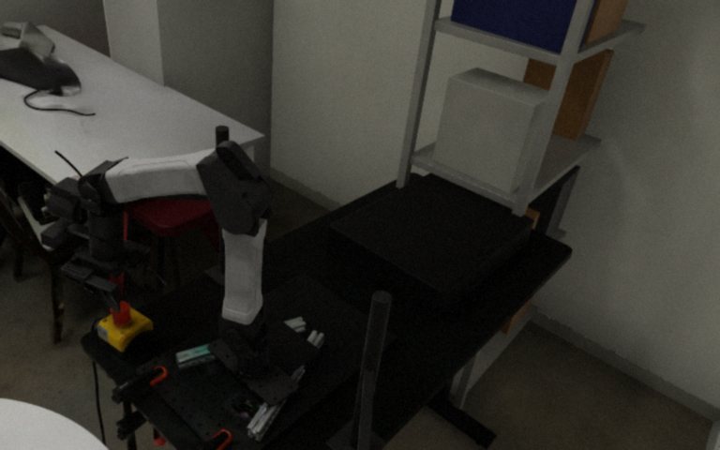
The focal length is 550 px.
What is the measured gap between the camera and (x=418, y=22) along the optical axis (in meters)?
2.371

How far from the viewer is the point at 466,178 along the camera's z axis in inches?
65.87

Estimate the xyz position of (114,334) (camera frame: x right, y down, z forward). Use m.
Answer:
(-0.483, 0.215, 1.084)

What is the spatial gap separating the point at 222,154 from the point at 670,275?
1.887 meters

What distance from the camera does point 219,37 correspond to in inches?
105.84

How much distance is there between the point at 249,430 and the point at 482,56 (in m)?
1.793

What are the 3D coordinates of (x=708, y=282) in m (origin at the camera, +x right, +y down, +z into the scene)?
(1.276, 0.211, 2.016)

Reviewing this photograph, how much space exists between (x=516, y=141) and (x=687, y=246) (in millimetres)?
949

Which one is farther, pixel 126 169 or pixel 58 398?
pixel 58 398

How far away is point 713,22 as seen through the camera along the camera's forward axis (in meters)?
1.718

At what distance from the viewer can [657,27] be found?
5.968ft

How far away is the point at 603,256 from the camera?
87.98 inches

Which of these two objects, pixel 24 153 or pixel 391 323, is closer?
pixel 391 323

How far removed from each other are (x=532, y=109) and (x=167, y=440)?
1.175 meters

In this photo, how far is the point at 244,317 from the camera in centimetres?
96.1

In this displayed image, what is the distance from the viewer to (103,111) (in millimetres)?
2273

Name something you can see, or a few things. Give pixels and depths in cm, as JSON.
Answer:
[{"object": "yellow emergency stop box", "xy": [127, 343], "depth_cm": 108.5}]

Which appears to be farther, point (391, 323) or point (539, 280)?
point (539, 280)
